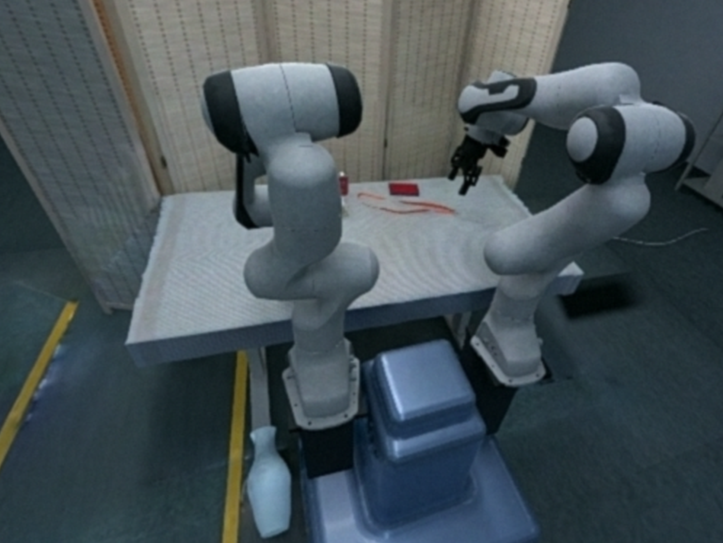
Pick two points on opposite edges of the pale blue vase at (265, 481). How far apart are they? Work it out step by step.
True size ≈ 14.0 cm
Endpoints: (247, 481), (290, 481)
Apparent size = 290 - 247 = 43 px
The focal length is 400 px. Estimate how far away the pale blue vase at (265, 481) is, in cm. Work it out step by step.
Depth = focal length * true size / apparent size = 400 * 14.0 / 43 = 130.2 cm
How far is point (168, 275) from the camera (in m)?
1.201
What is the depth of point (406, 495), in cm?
105.9
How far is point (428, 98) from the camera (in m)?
1.898
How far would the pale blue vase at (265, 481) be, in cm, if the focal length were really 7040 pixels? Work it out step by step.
Depth = focal length * true size / apparent size = 7040 * 14.0 / 43 = 2292.1 cm
